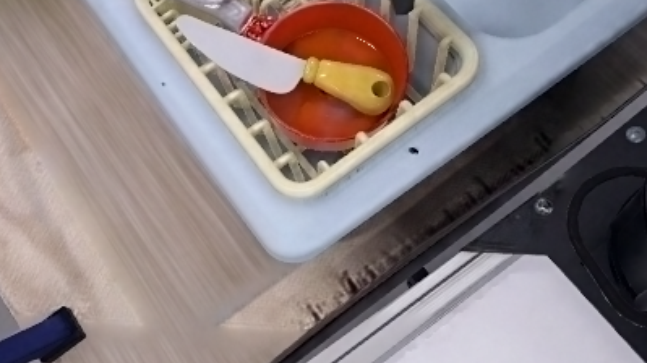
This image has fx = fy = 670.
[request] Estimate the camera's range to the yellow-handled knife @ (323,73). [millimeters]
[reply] 398 millimetres, roughly.
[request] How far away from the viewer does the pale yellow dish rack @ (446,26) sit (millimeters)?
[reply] It's roughly 378 millimetres from the lens.
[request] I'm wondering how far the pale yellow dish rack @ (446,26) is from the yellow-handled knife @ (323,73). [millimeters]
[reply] 72 millimetres or so.
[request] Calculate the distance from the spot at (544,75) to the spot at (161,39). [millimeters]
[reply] Roughly 216 millimetres.
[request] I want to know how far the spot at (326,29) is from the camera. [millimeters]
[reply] 432 millimetres or so.
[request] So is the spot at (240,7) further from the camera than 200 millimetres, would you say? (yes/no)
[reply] Yes
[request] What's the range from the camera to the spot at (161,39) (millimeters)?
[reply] Estimated at 399 millimetres.
